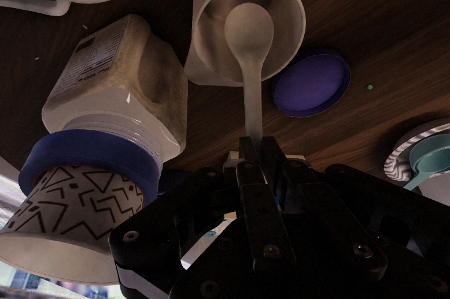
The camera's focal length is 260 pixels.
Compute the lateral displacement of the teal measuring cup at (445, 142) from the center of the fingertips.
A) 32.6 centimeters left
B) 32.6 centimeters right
B)
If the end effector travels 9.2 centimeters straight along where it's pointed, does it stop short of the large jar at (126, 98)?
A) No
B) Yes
A)
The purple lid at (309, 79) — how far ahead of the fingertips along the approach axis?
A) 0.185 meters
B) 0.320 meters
A)
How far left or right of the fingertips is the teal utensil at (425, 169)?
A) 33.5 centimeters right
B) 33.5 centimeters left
A)
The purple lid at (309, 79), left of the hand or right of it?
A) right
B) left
A)
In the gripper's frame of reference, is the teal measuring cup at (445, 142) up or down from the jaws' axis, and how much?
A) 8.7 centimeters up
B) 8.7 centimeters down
B)
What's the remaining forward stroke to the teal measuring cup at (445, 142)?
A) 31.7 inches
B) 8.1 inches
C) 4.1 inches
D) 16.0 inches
B)
